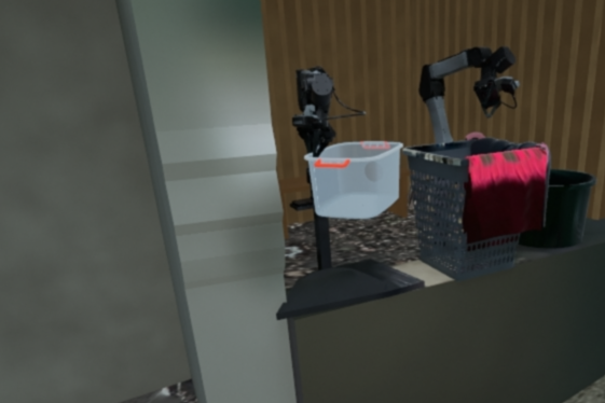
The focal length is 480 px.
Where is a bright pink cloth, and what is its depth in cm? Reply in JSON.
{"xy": [506, 207], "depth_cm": 142.5}
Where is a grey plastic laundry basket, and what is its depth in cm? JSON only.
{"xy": [436, 156], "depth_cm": 140.1}
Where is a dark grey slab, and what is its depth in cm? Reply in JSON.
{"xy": [363, 275], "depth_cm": 153.5}
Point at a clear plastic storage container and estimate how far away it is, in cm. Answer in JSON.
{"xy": [375, 188], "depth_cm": 131.1}
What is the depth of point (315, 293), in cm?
141.9
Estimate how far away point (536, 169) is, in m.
1.424
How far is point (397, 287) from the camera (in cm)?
143.4
